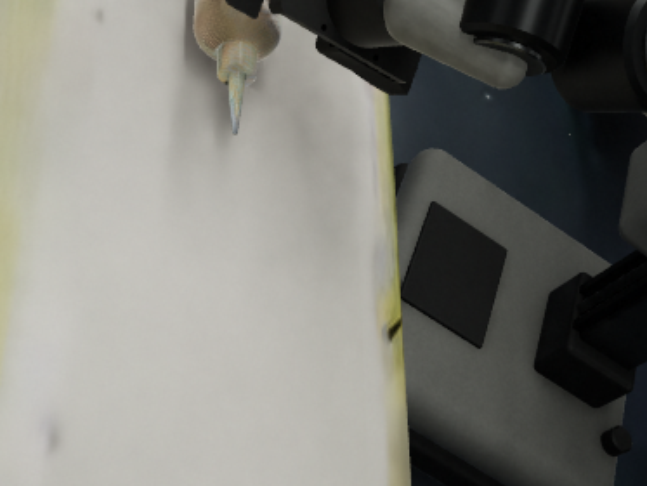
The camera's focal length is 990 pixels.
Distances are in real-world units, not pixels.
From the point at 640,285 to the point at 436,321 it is 0.3m.
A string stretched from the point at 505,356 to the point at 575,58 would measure 1.0m.
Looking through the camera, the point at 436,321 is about 1.4m away.
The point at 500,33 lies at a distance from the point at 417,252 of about 1.0m.
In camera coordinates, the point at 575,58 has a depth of 0.5m.
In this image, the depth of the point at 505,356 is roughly 1.5m.
